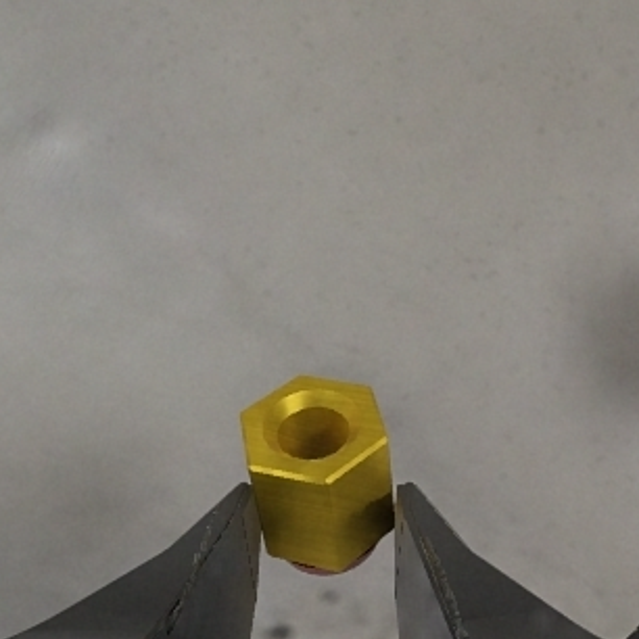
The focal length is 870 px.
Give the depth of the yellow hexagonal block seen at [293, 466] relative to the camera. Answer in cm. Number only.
13.1
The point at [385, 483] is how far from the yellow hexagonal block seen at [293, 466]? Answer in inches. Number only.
0.7
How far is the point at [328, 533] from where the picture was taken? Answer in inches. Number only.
5.3
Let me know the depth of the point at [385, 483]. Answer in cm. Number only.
13.8
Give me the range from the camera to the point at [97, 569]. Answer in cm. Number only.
26.3
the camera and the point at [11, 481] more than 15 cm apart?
yes
